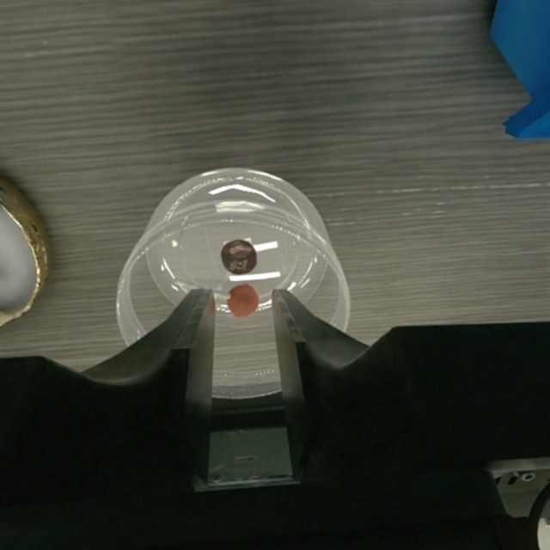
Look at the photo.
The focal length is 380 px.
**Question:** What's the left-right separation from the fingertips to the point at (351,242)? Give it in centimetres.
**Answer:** Right by 5.1cm

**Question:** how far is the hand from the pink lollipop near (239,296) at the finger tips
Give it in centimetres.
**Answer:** 3.0cm

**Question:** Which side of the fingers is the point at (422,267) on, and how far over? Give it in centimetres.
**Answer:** Right by 8.8cm

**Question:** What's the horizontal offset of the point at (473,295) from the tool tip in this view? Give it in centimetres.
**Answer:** Right by 11.9cm

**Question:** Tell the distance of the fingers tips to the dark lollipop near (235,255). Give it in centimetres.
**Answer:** 2.0cm

